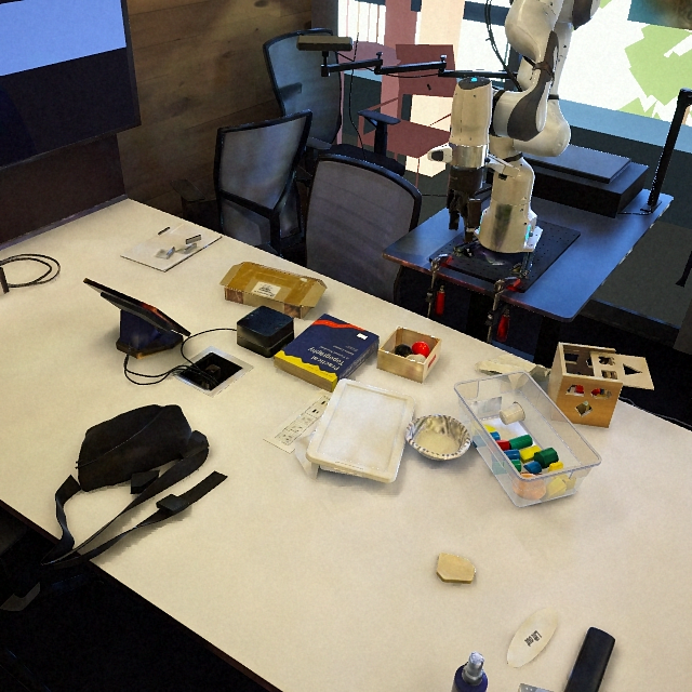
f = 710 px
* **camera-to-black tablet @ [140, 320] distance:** 1.87 m
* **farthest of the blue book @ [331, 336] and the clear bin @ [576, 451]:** The blue book
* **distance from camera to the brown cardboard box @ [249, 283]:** 2.14 m
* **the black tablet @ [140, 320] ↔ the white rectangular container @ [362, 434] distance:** 0.68 m
